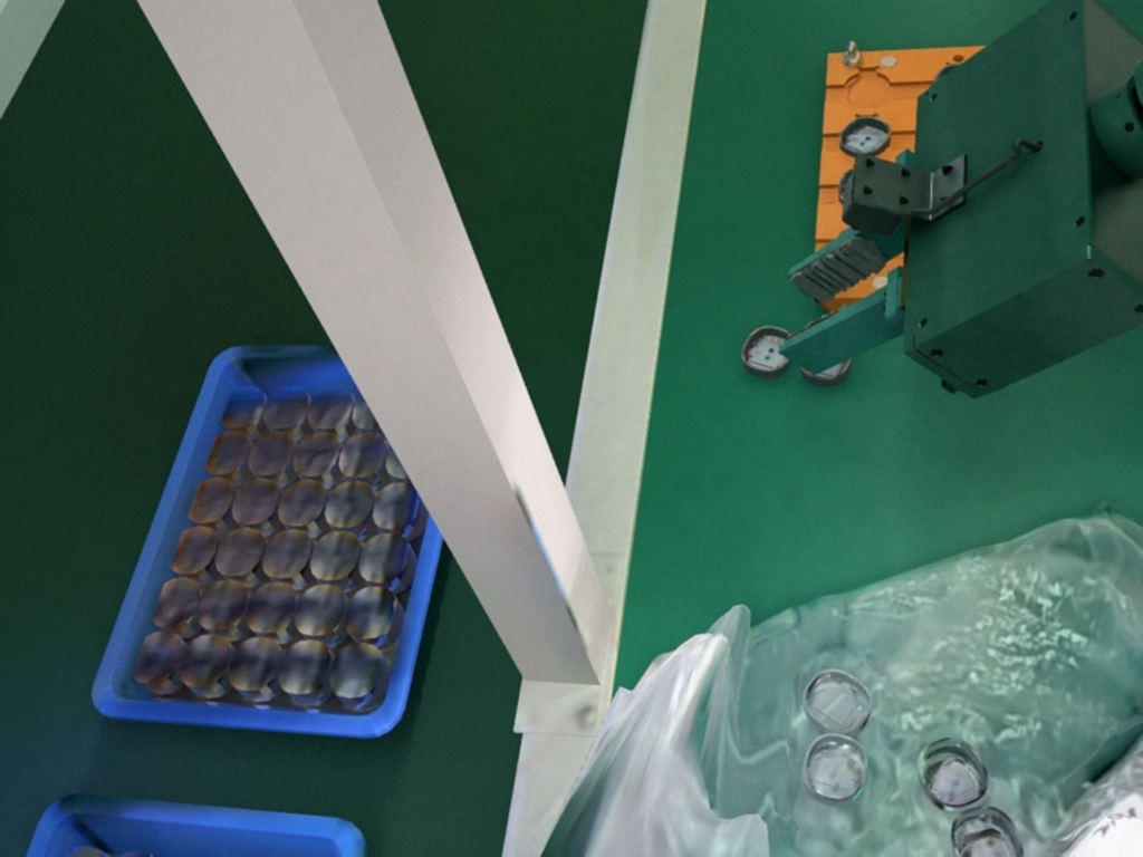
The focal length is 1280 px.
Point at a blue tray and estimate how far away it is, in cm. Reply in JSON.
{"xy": [115, 699], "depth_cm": 63.1}
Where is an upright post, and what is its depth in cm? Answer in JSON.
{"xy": [279, 116], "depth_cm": 29.9}
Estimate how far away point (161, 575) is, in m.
0.68
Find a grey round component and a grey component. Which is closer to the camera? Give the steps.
Grey round component: pixel (865, 134), depth: about 72.3 cm
Grey component: pixel (837, 763), depth: about 53.5 cm
Comparison: 53.5 < 72.3
Closer to the camera: grey component
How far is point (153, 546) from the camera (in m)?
0.68
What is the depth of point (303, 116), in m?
0.30
